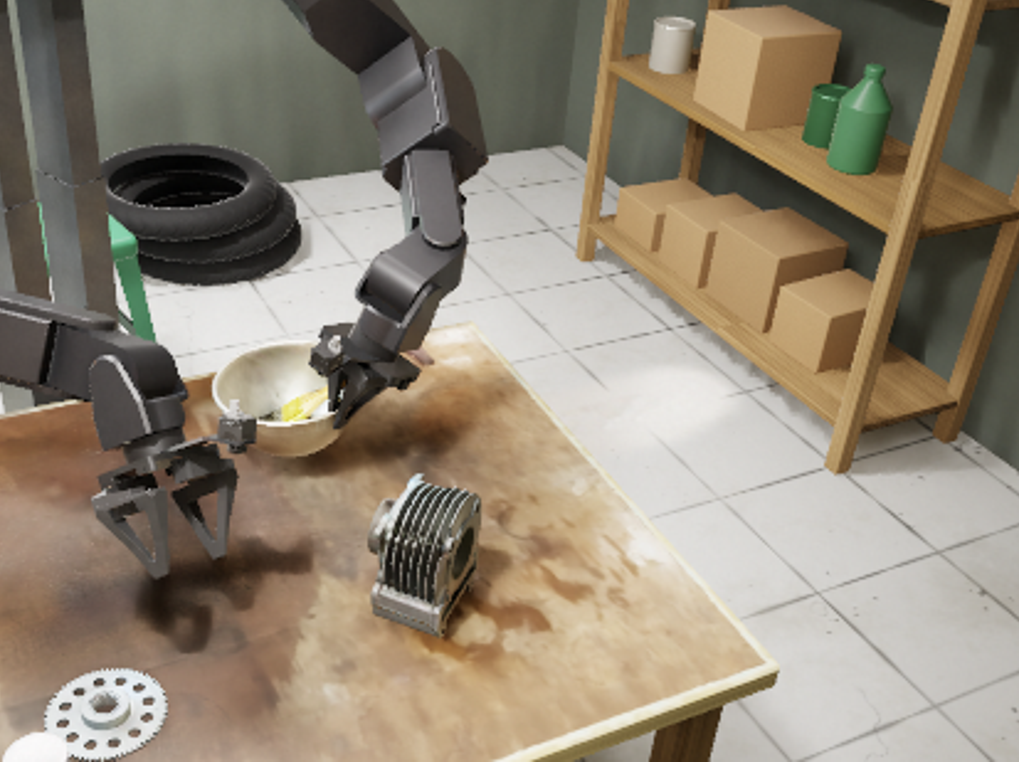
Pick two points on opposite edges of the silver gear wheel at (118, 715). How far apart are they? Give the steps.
Actual size ≈ 10.8 cm
Opposite edges: (44, 715), (167, 715)
Apparent size = 167 − 44 = 123 px
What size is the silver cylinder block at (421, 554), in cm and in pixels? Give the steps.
Actual size ≈ 14.3 cm
Opposite edges: (397, 623), (445, 488)
Apparent size = √((445 − 397)² + (623 − 488)²) = 143 px
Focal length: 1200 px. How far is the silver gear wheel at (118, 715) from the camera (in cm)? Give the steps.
Distance from the camera = focal length × actual size / apparent size = 1200 × 10.8 / 123 = 105.4 cm
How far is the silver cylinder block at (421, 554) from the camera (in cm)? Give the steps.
Distance from the camera = focal length × actual size / apparent size = 1200 × 14.3 / 143 = 120.0 cm
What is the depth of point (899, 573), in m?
2.34
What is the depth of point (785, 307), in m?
2.75
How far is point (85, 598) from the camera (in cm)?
119.5
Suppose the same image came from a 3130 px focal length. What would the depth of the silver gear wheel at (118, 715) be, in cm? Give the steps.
Distance from the camera = focal length × actual size / apparent size = 3130 × 10.8 / 123 = 274.8 cm
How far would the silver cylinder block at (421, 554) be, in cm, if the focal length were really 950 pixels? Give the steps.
Distance from the camera = focal length × actual size / apparent size = 950 × 14.3 / 143 = 95.0 cm
